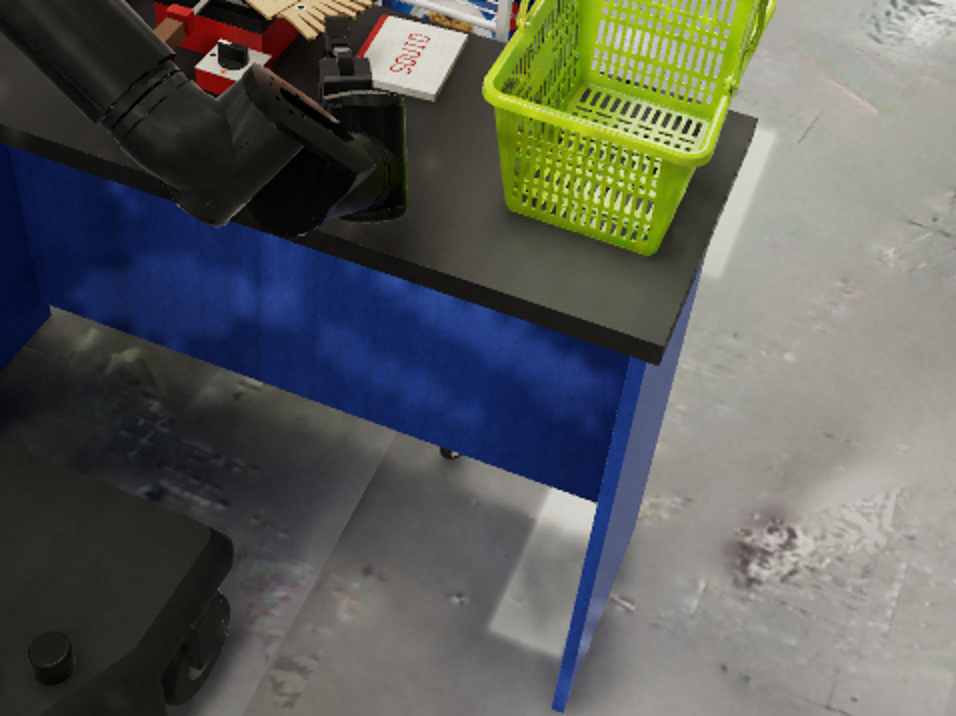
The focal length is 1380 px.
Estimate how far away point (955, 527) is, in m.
2.451
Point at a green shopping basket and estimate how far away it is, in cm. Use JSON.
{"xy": [679, 167], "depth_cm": 142.9}
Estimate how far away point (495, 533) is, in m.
2.354
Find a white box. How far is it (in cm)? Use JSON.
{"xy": [405, 61], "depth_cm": 176.4}
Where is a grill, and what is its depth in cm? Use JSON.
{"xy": [181, 21], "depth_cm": 164.5}
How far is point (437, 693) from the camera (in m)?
2.133
